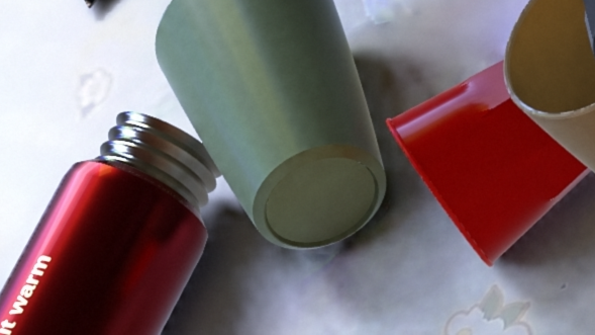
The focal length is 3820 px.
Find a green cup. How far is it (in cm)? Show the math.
Position in the image: (229, 55)
Edges: (195, 131), (358, 76)
Size in the image = √((358 - 195)² + (131 - 76)²) = 172 px
True size ≈ 6.6 cm
Distance from the camera = focal length × true size / size in the image = 3820 × 6.6 / 172 = 146.6 cm
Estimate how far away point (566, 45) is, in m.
1.30
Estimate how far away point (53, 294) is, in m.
1.45
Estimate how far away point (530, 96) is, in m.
1.28
